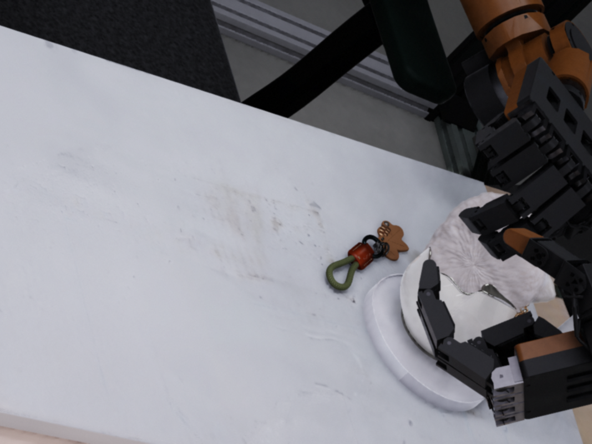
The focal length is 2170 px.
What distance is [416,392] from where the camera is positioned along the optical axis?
2.26 metres

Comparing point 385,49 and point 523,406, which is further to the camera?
point 385,49

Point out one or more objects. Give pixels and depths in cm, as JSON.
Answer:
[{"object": "keychain", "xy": [388, 237], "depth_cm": 241.2}]

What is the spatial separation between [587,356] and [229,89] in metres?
0.94

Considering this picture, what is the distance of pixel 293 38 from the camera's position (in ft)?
12.43

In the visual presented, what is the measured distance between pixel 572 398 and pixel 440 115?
1.94 metres

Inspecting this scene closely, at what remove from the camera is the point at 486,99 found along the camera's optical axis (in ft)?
8.11

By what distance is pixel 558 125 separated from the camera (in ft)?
7.30

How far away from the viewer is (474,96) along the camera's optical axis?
2.48m

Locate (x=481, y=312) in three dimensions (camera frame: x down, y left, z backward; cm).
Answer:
(9.4, -19.2, -224.3)

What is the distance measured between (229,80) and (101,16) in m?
0.20

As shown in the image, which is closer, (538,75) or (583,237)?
(538,75)

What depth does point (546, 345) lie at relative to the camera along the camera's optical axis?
197.0cm

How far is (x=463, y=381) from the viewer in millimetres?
2022

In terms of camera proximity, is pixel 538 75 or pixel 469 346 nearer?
pixel 469 346

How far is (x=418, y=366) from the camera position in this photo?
2277mm

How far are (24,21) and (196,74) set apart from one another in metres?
0.26

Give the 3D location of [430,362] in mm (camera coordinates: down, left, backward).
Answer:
(149, -142, -2294)
